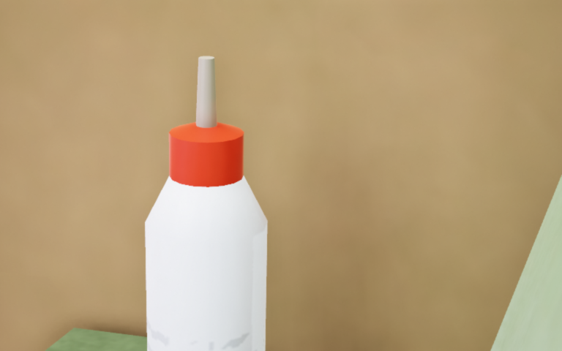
**Work out how far the white glue bottle at [222, 297] is from the camera's viewpoint.**
36.5 cm

**What's the range from the camera to pixel [11, 123]?**
44.3 cm

**I want to know how far pixel [227, 30] is from the camera.**
41.4 cm

**How far does the camera sit from pixel [243, 75]?**
41.7 cm

